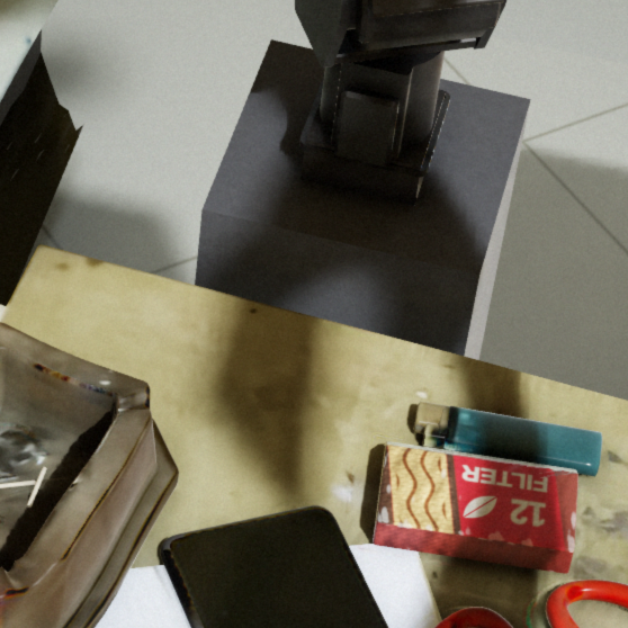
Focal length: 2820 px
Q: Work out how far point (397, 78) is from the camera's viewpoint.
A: Around 1.35 m.
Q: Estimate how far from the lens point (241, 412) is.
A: Around 1.29 m.
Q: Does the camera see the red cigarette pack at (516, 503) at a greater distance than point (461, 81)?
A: No.
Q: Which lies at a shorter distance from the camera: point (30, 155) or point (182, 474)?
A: Point (182, 474).
